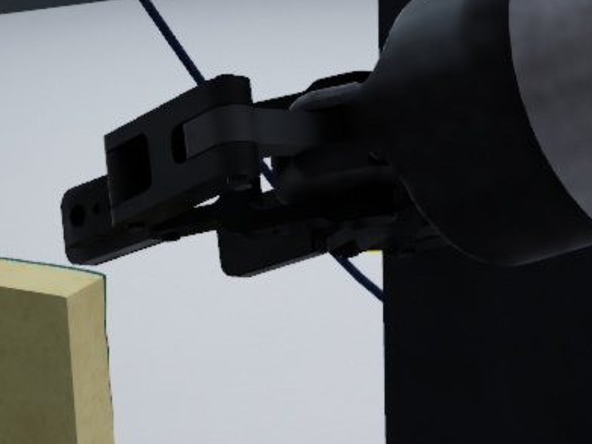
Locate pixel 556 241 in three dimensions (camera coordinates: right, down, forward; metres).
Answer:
(0.064, 0.005, 0.559)

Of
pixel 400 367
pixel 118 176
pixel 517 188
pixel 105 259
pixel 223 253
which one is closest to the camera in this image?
pixel 517 188

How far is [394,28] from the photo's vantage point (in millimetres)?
570

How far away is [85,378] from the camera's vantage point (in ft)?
2.199

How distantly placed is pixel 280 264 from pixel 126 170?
0.095 metres

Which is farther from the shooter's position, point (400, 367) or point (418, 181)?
point (400, 367)

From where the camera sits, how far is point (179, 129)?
1.882ft

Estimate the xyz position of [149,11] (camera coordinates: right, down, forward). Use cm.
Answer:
(-5.2, -7.4, 80.5)

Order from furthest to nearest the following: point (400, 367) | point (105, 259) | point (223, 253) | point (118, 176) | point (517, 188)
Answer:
1. point (400, 367)
2. point (223, 253)
3. point (105, 259)
4. point (118, 176)
5. point (517, 188)

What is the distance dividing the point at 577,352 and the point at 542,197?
6.42 inches

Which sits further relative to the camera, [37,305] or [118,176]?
[37,305]

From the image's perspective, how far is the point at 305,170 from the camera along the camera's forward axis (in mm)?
574

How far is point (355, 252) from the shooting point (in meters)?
0.662

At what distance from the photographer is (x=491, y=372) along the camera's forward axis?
71.7 cm

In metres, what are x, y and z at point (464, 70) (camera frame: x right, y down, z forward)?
(0.040, -0.036, 0.544)

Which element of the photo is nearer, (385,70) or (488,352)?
(385,70)

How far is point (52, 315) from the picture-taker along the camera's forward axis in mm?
659

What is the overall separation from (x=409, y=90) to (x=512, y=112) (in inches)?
1.25

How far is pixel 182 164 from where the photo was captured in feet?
1.865

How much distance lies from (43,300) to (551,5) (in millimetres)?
205

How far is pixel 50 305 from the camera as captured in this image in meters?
0.658

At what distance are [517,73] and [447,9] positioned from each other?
3.9cm

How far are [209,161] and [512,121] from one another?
0.249 feet
